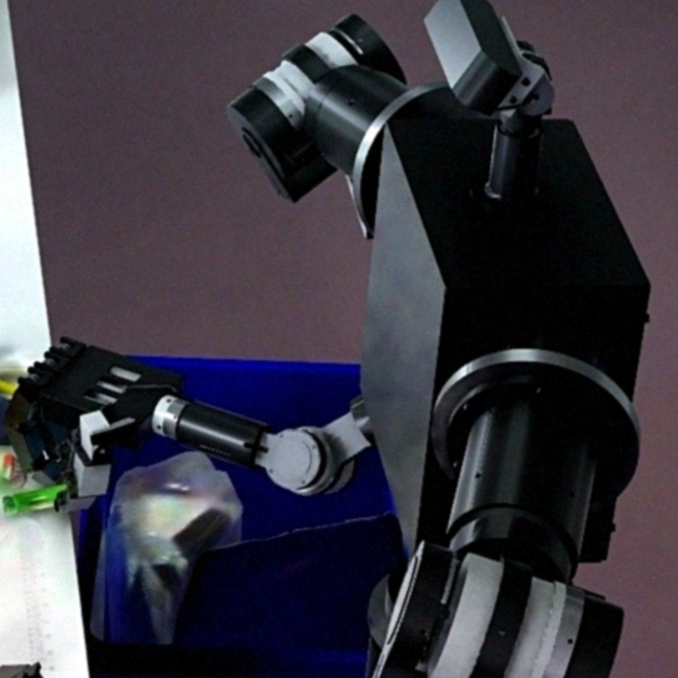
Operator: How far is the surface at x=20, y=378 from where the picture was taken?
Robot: about 3.00 metres
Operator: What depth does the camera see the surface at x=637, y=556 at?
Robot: about 4.33 metres
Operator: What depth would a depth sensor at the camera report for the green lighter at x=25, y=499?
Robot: about 3.03 metres
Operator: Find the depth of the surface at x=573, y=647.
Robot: about 2.03 metres
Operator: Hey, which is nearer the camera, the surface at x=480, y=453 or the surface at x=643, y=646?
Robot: the surface at x=480, y=453
